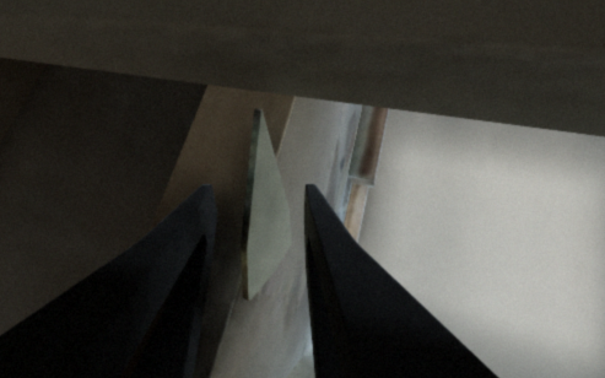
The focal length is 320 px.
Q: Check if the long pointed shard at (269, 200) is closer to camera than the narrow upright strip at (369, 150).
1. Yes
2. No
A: 1. Yes
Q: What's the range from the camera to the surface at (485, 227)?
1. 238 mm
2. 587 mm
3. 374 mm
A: 3. 374 mm
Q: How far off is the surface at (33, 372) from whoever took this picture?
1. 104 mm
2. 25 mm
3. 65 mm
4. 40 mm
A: 4. 40 mm
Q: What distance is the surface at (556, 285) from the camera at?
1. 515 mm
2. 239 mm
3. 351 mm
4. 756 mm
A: 3. 351 mm
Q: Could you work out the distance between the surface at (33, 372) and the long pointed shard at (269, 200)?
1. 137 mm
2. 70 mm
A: 2. 70 mm
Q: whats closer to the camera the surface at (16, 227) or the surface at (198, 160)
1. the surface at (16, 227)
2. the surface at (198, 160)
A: 2. the surface at (198, 160)
